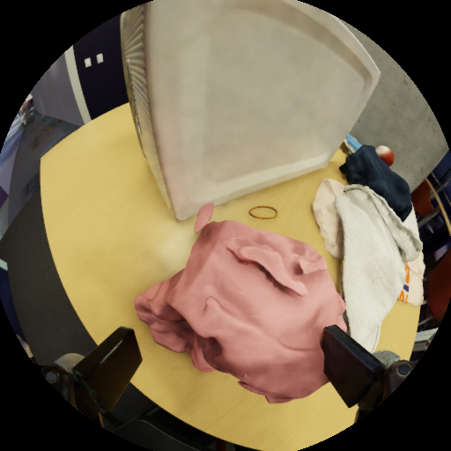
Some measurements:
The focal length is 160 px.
> Please say whether the pale pink shirt @ (334, 239) lies to the right of the robot's hand. True or false?
True
> In gripper-forward terms, how far away is the pale pink shirt @ (334, 239) from the tips? Report lengths in mm.
Around 152mm
> To point my fingers straight at the pale pink shirt @ (334, 239), up or down in my image?
Up
> How far apart sideways are the gripper tips and the white towel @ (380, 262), and in what direction? Report lengths in mm.
Right by 226mm
